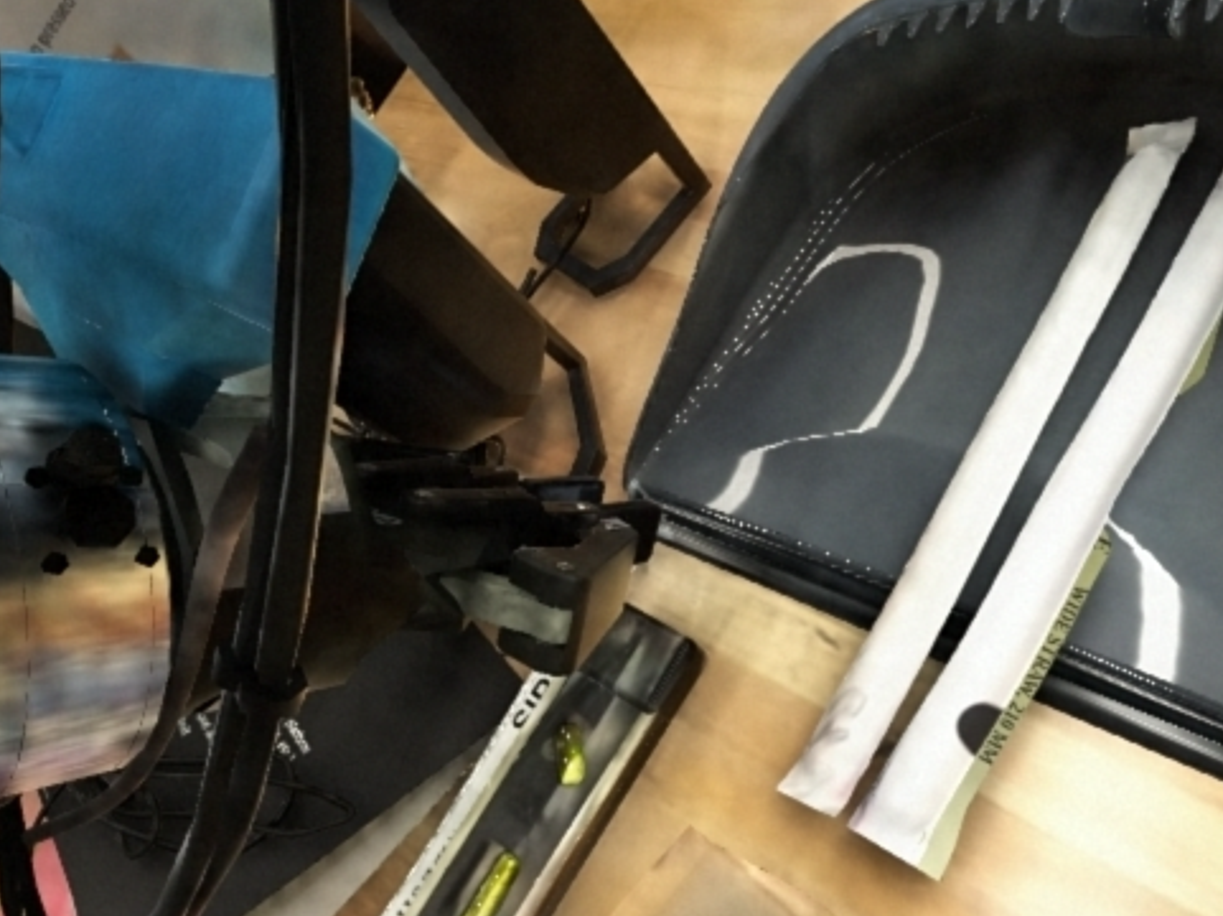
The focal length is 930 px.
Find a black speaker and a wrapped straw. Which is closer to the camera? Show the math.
Black speaker: at (481, 59), depth ~ 31.5 cm
Wrapped straw: at (847, 726), depth ~ 26.2 cm
Comparison: 26.2 < 31.5
Answer: wrapped straw
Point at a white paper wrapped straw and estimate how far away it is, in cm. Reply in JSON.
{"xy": [934, 790], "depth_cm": 25.0}
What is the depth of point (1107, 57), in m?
0.32
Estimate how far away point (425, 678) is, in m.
0.36
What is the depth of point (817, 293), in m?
0.35
